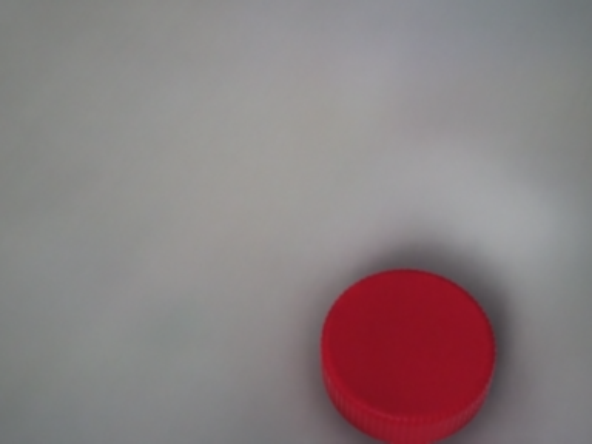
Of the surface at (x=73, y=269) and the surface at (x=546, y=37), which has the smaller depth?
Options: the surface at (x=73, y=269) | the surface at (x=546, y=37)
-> the surface at (x=73, y=269)
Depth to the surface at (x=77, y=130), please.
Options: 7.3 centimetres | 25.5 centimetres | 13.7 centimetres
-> 25.5 centimetres
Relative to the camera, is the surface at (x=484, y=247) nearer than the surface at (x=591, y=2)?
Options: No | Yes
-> Yes
